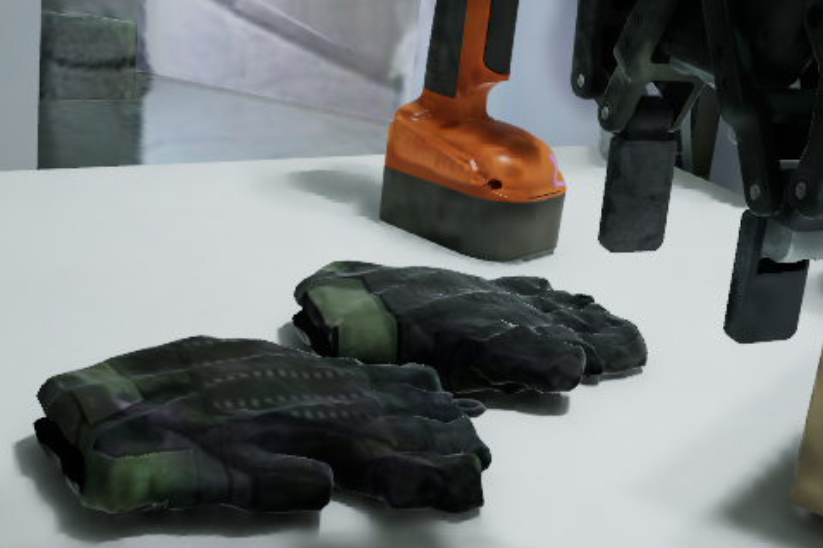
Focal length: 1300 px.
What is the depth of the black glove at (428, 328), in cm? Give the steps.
Real span: about 17.1 cm
Edges: (292, 316), (647, 349)
Span in pixels = sqrt((647 - 292)^2 + (349 - 316)^2) = 357 px
Distance = focal length * real span / span in pixels = 1300 * 17.1 / 357 = 62.3 cm
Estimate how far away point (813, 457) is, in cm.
50.1
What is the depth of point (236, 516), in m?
0.464
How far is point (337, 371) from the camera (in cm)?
53.3
